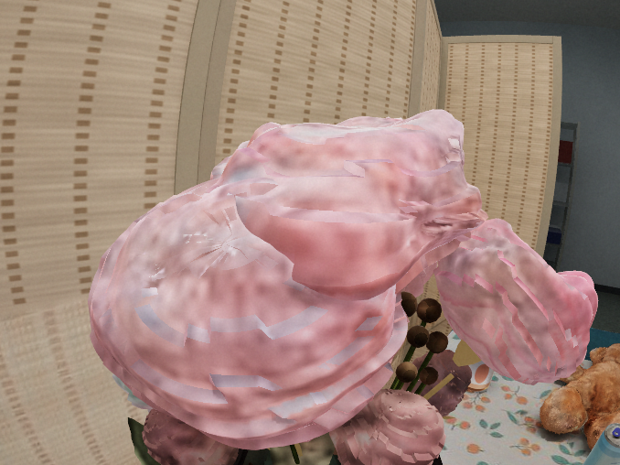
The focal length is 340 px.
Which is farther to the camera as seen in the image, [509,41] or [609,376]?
[509,41]

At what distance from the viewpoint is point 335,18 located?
50.1cm

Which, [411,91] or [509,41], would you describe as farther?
[509,41]

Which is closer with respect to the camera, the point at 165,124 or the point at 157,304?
the point at 157,304

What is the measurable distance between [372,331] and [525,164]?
44.99 inches

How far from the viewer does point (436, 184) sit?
63 millimetres

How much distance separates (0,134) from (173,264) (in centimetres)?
37.6

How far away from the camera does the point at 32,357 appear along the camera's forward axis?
307mm

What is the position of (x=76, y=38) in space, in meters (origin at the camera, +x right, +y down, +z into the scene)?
(-0.270, -0.203, 0.273)

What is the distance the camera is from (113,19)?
29.5 centimetres

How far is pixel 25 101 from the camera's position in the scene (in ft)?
0.839

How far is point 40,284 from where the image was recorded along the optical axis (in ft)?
1.016

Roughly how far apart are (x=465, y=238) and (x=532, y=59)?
1.184 m

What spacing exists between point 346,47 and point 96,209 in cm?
47.2

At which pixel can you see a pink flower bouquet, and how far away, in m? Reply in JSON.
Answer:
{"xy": [251, 322], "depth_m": 0.047}

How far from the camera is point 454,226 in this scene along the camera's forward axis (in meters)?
0.061

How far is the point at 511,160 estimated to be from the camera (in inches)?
37.94

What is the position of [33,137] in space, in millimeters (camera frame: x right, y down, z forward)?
(-303, -90, 273)
